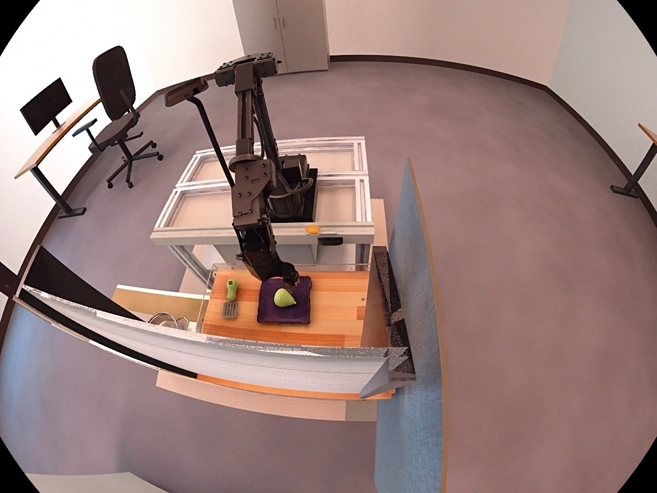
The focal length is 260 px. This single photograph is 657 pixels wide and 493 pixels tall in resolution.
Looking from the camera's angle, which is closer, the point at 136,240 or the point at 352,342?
the point at 352,342

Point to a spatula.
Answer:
(232, 290)

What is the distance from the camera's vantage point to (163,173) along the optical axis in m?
1.724

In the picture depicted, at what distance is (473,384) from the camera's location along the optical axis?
2.643 ft

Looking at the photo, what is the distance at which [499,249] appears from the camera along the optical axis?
1130 millimetres

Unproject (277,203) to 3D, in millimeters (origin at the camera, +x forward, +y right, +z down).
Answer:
(607, -121, -103)

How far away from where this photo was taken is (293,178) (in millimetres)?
582

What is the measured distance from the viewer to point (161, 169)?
1768 mm

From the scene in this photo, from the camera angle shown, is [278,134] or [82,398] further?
[278,134]

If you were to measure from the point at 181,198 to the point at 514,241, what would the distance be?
1546 mm

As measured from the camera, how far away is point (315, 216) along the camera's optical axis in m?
0.713

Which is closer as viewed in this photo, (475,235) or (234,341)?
(234,341)

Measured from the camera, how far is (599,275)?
0.958m

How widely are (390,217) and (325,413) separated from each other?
3.096 ft

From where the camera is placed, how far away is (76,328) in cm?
18.8

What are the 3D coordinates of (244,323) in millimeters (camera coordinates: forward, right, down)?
(501, -172, 157)

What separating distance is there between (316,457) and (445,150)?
186.2cm

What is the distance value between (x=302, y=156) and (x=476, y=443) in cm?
117.1
